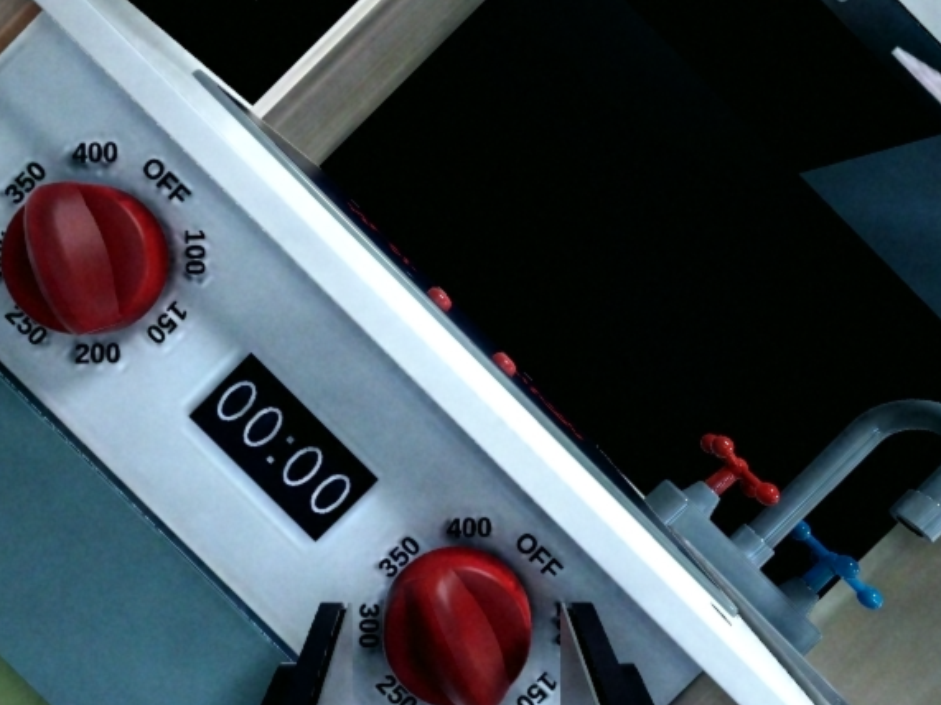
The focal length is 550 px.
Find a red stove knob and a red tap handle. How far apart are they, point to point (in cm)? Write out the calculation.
Red stove knob: at (455, 643), depth ≈ 12.9 cm
Red tap handle: at (717, 485), depth ≈ 34.2 cm
Offset across the image ≈ 17.2 cm
Depth offset = 34.2 - 12.9 = 21.3 cm
Total distance = sqrt(offset across the image^2 + depth offset^2) = sqrt(17.2^2 + 21.3^2) = 27.4 cm
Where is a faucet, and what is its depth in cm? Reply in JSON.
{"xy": [803, 493], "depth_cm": 34.1}
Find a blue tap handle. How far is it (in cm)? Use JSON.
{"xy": [851, 570], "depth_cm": 32.1}
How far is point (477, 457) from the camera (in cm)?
14.6
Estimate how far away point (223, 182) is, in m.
0.13
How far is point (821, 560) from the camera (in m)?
0.35
